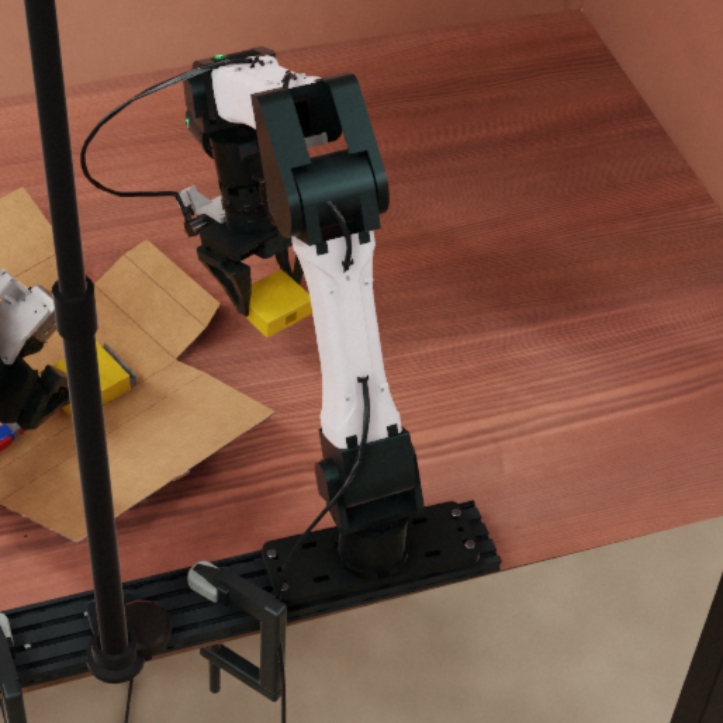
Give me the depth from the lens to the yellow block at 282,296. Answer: 1.85 m
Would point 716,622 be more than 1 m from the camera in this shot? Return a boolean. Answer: true
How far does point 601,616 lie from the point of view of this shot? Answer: 2.66 m
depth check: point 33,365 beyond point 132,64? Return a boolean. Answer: false
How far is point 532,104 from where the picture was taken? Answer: 2.20 m
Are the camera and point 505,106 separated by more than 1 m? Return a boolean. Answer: true
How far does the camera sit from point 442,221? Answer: 2.06 m
